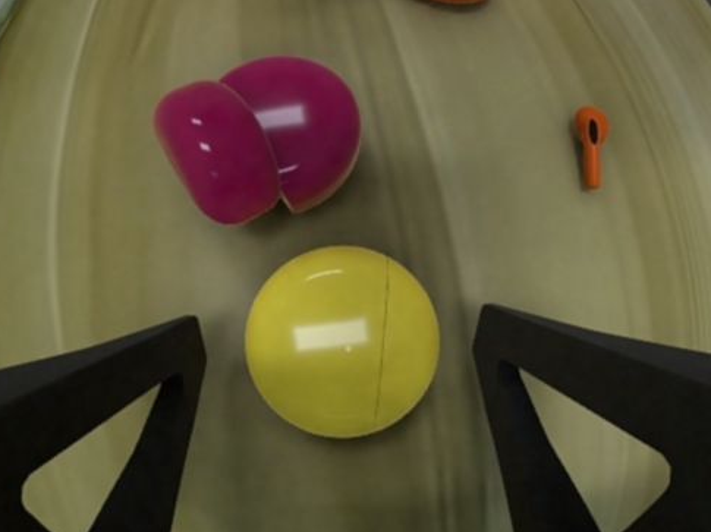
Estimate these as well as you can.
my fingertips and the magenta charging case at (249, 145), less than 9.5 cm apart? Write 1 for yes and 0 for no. 1
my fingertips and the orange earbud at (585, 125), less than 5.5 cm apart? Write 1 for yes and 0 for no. 0
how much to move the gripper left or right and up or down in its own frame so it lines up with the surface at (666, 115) 16.6 cm right; 7.0 cm up
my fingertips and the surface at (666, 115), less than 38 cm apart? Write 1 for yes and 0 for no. 1
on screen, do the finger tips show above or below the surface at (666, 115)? below
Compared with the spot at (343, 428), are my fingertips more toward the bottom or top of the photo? top
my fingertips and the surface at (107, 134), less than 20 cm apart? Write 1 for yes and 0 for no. 1
